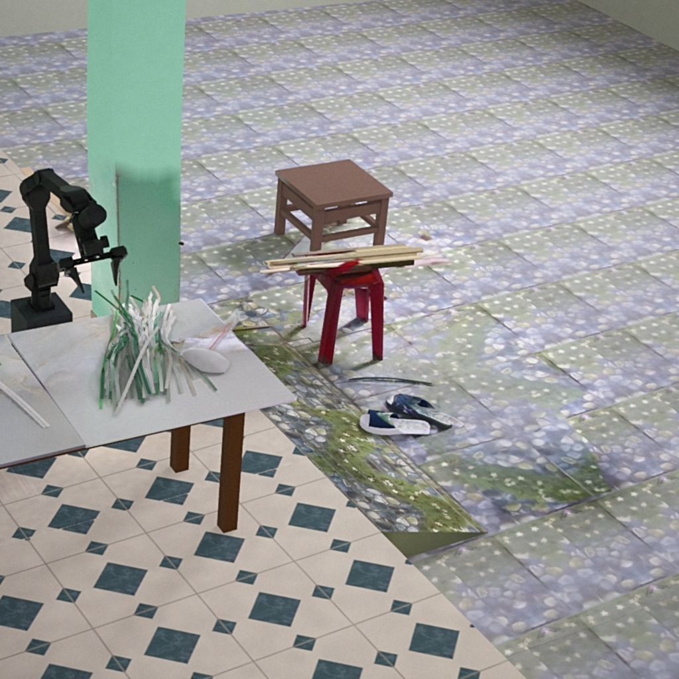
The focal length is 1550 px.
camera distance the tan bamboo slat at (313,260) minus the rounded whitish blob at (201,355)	1.23 meters
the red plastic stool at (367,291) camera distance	5.84 meters
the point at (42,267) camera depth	4.44 meters
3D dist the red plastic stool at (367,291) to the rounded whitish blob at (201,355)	1.60 meters
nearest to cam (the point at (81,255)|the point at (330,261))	the point at (81,255)
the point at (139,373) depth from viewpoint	4.24 meters
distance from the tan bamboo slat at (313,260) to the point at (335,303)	0.20 meters
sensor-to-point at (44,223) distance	4.43 meters
